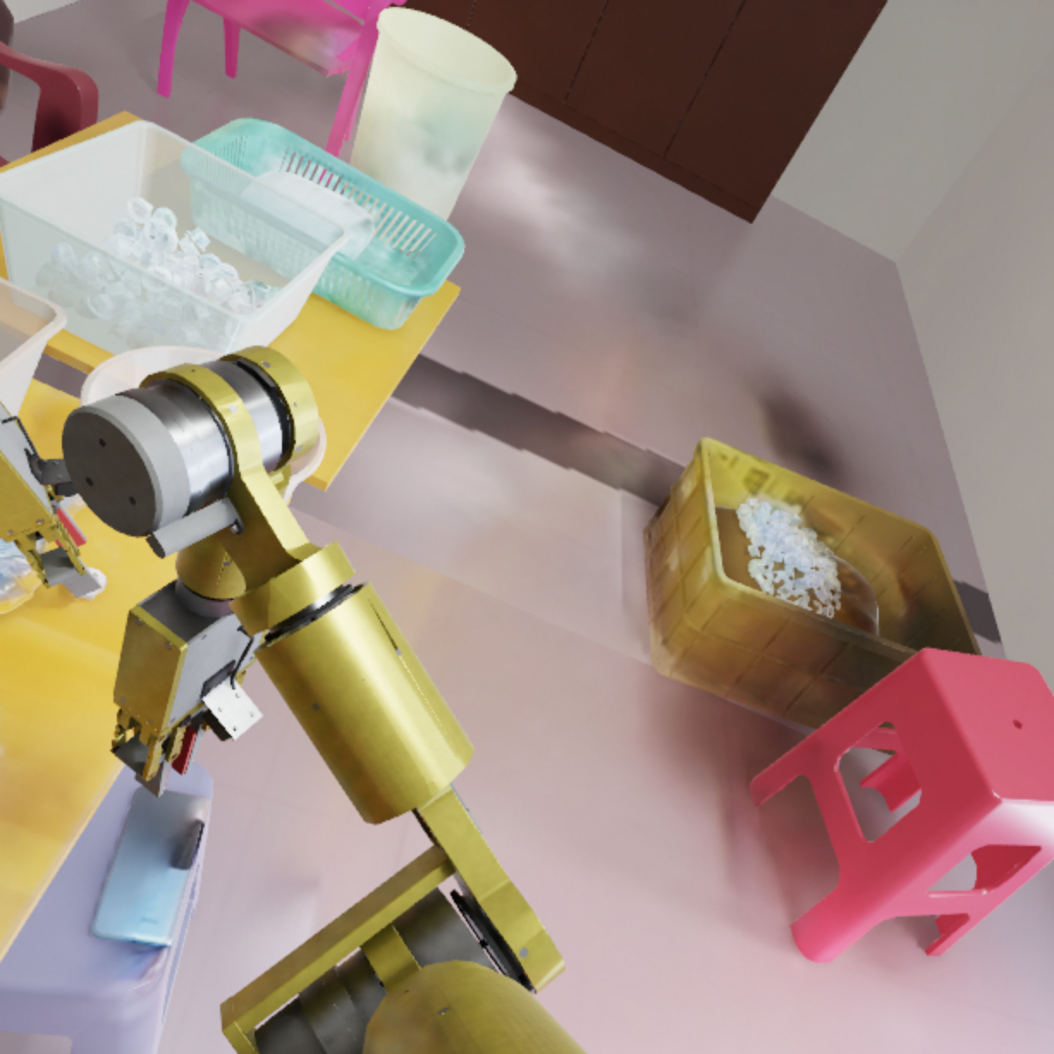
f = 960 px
[INFO] distance camera to the cream bin (m): 2.38
[INFO] distance camera to the phone (m): 0.92
[INFO] distance camera to the turquoise basket near (401, 279) (m): 1.54
[INFO] distance camera to the red stool near (975, 736) (m): 1.44
[INFO] width across the phone (m): 0.07
[INFO] direct distance the red stool near (975, 736)–the turquoise basket near (401, 279) (m): 1.13
[INFO] the phone real-world length (m): 0.15
